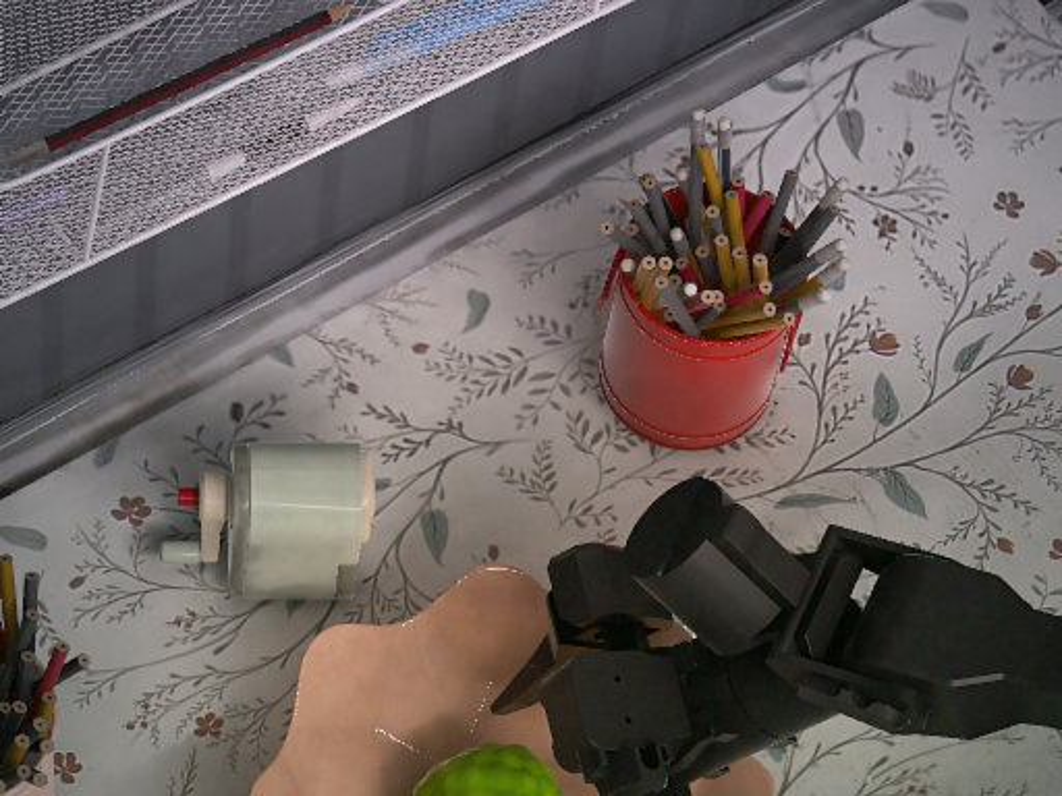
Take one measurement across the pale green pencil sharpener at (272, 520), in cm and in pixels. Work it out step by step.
Physical size ≈ 8.6 cm
Edge pixels: (199, 520), (372, 520)
Size in pixels = 372 - 199 = 173 px
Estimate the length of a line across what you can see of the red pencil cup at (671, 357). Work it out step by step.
Physical size ≈ 9.4 cm
Edge pixels: (605, 333), (771, 394)
Size in pixels = √((771 - 605)² + (394 - 333)²) = 177 px
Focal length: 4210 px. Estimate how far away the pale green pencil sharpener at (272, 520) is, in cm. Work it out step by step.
Depth = focal length × physical size / size in pixels = 4210 × 8.6 / 173 = 209.3 cm
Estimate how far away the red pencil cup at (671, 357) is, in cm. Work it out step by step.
Depth = focal length × physical size / size in pixels = 4210 × 9.4 / 177 = 223.6 cm
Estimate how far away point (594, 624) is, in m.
1.993
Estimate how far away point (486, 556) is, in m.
2.161
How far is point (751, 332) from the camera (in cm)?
209.0
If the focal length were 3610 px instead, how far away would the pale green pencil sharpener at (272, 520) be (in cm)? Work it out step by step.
Depth = focal length × physical size / size in pixels = 3610 × 8.6 / 173 = 179.5 cm
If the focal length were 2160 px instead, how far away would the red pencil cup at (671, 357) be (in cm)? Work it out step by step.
Depth = focal length × physical size / size in pixels = 2160 × 9.4 / 177 = 114.7 cm
